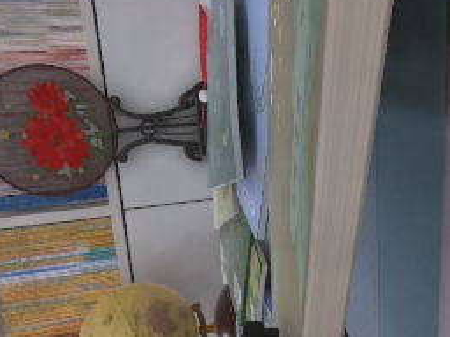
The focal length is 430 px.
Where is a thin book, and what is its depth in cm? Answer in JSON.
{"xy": [229, 207], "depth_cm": 45.2}
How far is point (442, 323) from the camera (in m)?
0.17
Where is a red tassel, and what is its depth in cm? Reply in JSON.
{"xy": [204, 78], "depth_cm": 74.9}
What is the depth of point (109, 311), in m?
0.71
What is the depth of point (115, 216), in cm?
82.1
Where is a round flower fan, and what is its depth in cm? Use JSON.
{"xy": [55, 127], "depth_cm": 73.6}
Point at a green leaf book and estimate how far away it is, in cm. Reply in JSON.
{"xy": [257, 265], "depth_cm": 42.2}
